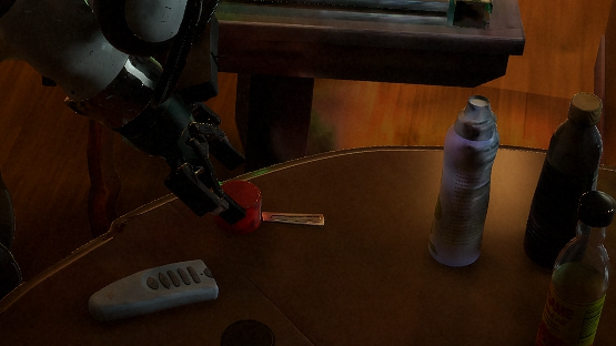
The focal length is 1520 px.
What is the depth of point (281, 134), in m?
2.09
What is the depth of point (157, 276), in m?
1.55
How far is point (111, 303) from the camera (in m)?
1.51
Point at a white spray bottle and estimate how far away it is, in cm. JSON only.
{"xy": [467, 148], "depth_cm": 153.6}
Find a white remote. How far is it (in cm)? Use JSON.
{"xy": [158, 294], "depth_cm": 152.7}
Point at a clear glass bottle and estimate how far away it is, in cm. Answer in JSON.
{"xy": [557, 334], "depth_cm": 149.8}
